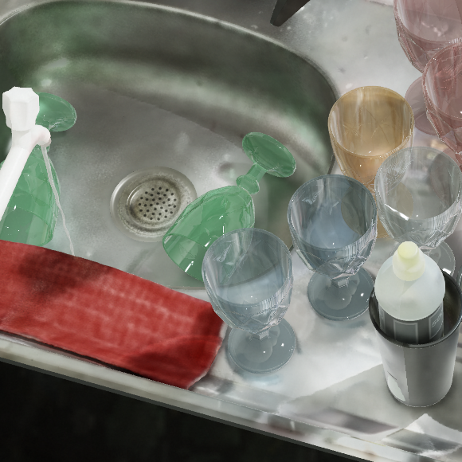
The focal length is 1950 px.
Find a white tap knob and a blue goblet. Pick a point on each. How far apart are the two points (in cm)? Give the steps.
White tap knob: pixel (23, 116), depth ≈ 166.1 cm
Blue goblet: pixel (230, 278), depth ≈ 177.6 cm
Difference in the image plane ≈ 21.6 cm
Depth difference = 177.6 − 166.1 = 11.5 cm
Distance = √(difference in the image plane² + depth difference²) = √(21.6² + 11.5²) = 24.5 cm
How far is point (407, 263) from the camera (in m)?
1.601
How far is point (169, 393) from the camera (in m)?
1.768
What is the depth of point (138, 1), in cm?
204.1
